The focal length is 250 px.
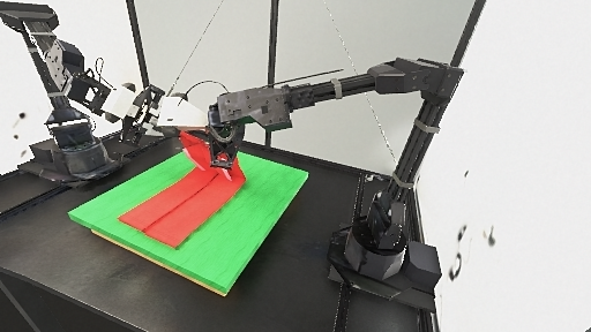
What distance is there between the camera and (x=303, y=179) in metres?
0.799

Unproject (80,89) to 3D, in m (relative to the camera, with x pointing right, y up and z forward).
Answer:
(-0.445, 0.159, 0.523)

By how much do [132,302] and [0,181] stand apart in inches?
25.68

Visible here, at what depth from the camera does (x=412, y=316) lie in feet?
1.724

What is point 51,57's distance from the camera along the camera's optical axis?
0.530 m

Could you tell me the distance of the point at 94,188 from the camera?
76.9cm

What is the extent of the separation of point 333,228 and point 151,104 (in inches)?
22.22

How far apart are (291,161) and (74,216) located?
679mm

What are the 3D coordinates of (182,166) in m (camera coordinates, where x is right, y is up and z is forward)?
(-0.352, -0.002, 0.792)

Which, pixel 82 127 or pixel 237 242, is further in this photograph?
pixel 82 127

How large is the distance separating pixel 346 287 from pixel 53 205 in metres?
0.801

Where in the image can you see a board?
[222,249]

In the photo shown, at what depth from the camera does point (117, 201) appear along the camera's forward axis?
0.629 m

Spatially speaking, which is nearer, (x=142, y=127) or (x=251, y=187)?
(x=142, y=127)

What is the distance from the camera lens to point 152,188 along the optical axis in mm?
685

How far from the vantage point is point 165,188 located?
0.691m

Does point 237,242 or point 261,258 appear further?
point 261,258

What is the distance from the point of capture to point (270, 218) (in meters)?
0.631
